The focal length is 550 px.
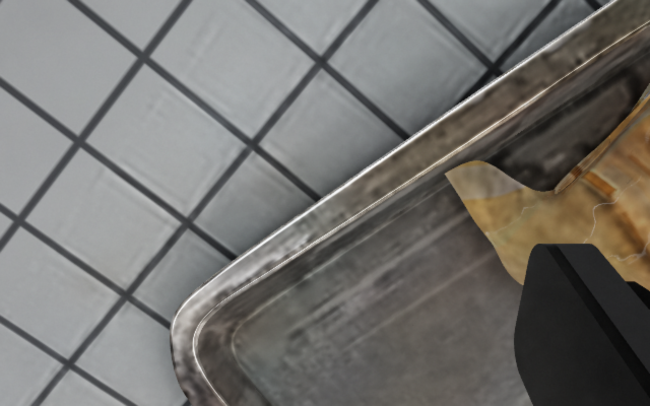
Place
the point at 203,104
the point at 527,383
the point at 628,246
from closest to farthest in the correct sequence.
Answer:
the point at 527,383, the point at 628,246, the point at 203,104

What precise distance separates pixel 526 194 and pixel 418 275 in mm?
50

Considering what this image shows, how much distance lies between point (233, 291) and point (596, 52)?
0.144m

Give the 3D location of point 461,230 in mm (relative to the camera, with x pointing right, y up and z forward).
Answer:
(51, -10, 205)

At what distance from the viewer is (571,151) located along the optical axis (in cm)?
19.9

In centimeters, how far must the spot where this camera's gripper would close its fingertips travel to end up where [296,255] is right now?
10.6

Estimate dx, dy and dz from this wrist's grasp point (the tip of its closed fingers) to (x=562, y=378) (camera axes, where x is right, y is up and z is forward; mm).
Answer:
(43, -10, -19)

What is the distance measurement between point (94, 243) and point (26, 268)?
2.8 cm

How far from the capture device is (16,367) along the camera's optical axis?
0.218 meters

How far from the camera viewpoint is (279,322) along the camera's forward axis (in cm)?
21.2

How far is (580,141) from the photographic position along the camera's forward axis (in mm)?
198

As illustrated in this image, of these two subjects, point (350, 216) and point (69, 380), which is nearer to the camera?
point (350, 216)

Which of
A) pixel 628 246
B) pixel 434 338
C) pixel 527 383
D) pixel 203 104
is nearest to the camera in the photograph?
pixel 527 383

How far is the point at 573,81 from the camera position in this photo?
18.3cm

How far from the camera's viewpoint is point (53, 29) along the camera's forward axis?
0.186 metres

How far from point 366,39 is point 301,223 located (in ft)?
0.222

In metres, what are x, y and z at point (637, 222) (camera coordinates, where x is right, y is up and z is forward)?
(0.097, -0.006, 0.172)

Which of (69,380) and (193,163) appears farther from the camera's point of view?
(69,380)

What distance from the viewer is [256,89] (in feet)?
0.636

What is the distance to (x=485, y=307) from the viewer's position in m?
0.213

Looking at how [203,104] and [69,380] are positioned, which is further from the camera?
[69,380]

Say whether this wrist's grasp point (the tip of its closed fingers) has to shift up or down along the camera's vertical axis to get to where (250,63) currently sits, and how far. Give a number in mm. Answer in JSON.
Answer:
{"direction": "up", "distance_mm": 60}

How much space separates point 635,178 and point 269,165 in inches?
4.75

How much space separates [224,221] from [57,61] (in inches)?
3.13

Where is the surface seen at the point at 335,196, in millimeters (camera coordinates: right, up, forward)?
(4, 2, 187)

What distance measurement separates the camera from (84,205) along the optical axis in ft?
0.664

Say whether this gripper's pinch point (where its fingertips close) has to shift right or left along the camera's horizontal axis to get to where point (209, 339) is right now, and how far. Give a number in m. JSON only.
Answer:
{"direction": "left", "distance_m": 0.029}
